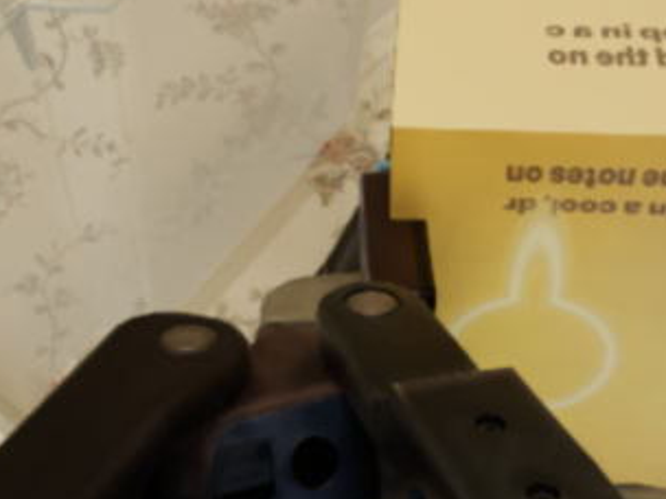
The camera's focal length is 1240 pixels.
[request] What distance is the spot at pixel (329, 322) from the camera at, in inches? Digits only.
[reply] 4.7
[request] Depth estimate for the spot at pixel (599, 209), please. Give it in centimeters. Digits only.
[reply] 14.5
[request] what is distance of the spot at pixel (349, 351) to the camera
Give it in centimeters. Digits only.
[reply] 11.5
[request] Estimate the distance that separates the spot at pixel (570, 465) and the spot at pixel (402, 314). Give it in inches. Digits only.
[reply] 1.3
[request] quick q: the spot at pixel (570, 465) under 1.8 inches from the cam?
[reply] no
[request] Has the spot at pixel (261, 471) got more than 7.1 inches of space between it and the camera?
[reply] no
